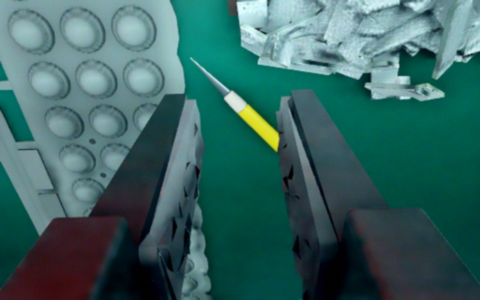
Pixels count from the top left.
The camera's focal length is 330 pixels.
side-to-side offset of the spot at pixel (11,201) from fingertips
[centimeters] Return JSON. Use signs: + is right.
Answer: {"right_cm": -14.3}
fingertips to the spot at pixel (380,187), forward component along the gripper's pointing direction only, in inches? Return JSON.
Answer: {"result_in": 3.8}
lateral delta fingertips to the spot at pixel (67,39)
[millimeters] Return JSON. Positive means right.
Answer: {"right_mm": -78}
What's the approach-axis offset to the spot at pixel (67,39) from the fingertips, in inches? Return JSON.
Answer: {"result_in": 3.6}
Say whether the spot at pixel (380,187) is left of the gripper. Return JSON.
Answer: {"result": false}
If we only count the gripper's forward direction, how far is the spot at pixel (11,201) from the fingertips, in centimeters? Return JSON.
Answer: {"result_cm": 9.5}
